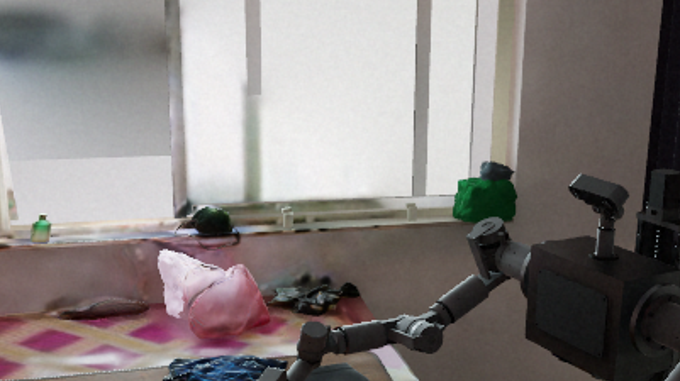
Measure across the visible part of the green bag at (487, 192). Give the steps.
Real size ≈ 20.9 cm
Edge pixels: (456, 192), (515, 192)
Size in the image = 515 - 456 = 59 px
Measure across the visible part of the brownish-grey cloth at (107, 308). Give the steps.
Real size ≈ 28.2 cm
Edge pixels: (57, 315), (147, 303)
Size in the image = sqrt((147 - 57)^2 + (315 - 303)^2) = 91 px
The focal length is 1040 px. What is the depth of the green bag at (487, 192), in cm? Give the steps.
Distance from the camera = focal length * real size / size in the image = 1040 * 20.9 / 59 = 368.4 cm
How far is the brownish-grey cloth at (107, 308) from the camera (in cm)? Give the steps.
Distance from the camera = focal length * real size / size in the image = 1040 * 28.2 / 91 = 322.3 cm
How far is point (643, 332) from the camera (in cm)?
223.9
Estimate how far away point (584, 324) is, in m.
2.354
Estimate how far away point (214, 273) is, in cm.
320.0
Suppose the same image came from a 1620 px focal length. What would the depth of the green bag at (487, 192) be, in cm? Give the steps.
Distance from the camera = focal length * real size / size in the image = 1620 * 20.9 / 59 = 573.9 cm
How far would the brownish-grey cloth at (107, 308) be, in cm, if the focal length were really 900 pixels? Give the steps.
Distance from the camera = focal length * real size / size in the image = 900 * 28.2 / 91 = 278.9 cm
